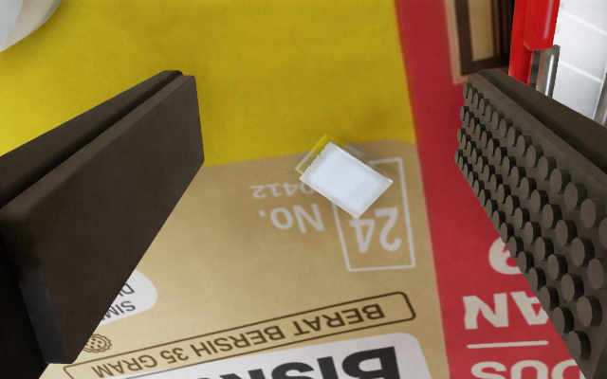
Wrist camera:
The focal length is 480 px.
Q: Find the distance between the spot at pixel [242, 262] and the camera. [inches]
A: 7.1 inches
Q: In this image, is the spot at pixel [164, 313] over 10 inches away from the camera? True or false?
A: false
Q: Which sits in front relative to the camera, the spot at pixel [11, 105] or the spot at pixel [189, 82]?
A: the spot at pixel [189, 82]
